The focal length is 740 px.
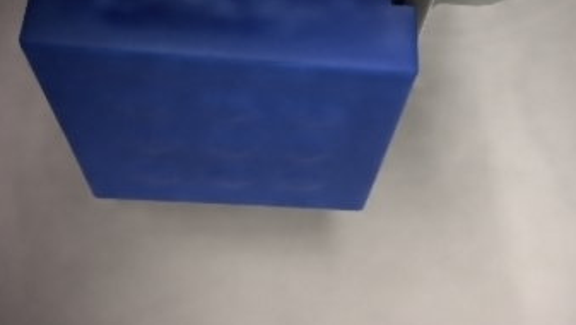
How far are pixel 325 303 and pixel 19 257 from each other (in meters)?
0.089

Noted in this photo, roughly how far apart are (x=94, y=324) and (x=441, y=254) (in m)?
0.104

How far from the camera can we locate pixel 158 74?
106mm

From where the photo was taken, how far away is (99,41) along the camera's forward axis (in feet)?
0.331

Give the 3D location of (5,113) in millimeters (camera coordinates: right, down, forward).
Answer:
(-87, -15, 241)

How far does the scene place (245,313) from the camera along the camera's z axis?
0.713 feet

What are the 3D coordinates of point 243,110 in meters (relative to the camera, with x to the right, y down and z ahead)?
(-0.007, -0.008, 0.114)

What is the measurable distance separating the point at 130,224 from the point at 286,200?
9.3cm

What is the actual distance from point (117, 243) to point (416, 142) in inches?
3.93

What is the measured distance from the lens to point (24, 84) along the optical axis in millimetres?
246

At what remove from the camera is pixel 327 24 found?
0.345 feet

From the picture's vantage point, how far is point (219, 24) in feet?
0.341

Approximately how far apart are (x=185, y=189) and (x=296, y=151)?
2.8 centimetres

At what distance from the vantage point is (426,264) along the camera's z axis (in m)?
0.226

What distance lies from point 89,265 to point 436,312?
0.103m

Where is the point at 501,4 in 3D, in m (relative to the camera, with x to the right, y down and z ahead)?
(0.081, -0.060, 0.271)

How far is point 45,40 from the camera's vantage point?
0.101 metres

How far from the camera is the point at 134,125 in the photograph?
121mm
